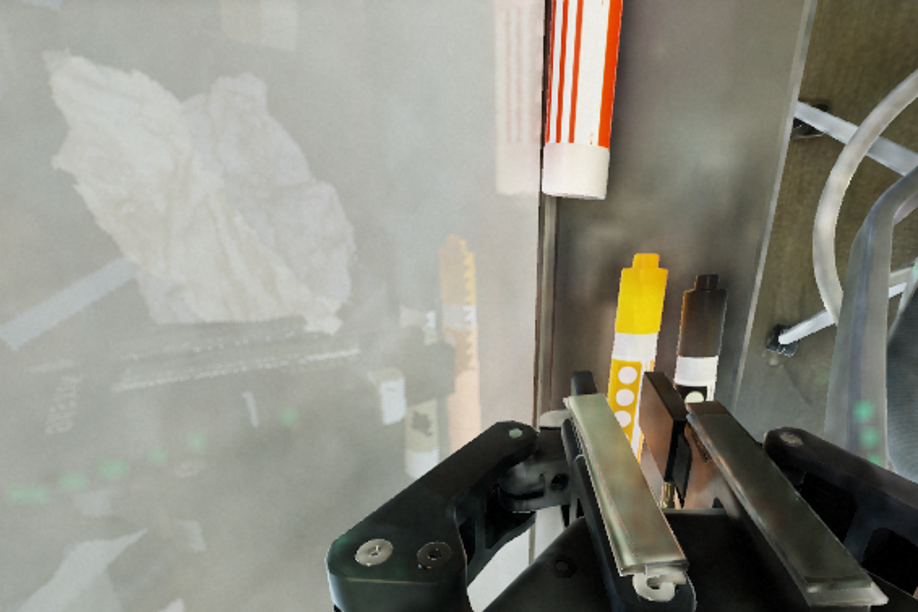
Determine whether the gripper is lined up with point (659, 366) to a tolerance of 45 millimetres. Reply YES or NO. YES
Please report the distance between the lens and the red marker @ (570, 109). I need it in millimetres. around 160 millimetres
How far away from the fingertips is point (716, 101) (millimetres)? around 105 millimetres
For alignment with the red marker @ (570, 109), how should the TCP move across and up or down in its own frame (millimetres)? 18 millimetres to the left, then 97 millimetres up
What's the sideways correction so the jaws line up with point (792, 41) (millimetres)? 47 millimetres to the right
